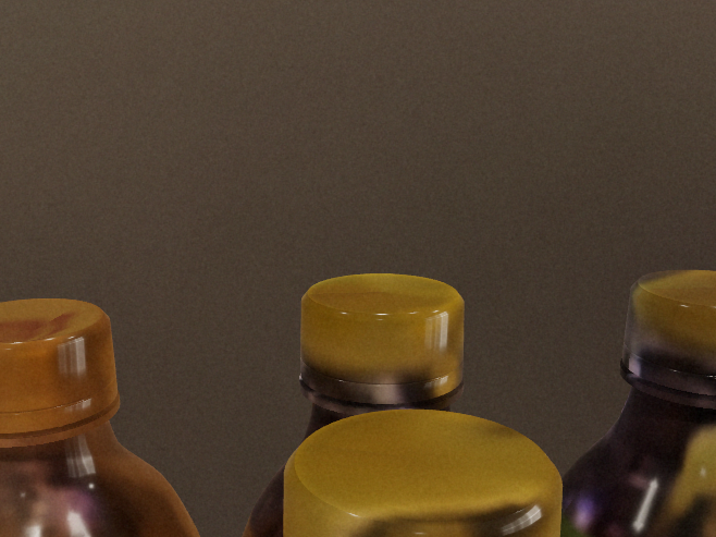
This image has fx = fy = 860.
camera to point (87, 450) distance pls
(Unit: millimeters)
=> 156 millimeters
How far is point (584, 522) from point (643, 443)? (Unit: millimeters)
=> 19 millimeters
How far are point (38, 436) and point (36, 356) from each other? (Unit: millimeters)
=> 14 millimeters
Which is nearest the camera out of point (391, 454) and point (38, 436)?
=> point (391, 454)
Please estimate how far point (87, 450) lies from point (449, 535). (Unit: millimeters)
=> 95 millimeters
the depth at point (643, 443)? (Unit: millimeters)
=> 167 millimeters
Estimate depth: point (584, 522). (Unit: millimeters)
=> 169 millimeters
Give me the depth of point (36, 356). (Unit: millimeters)
=> 144 millimeters
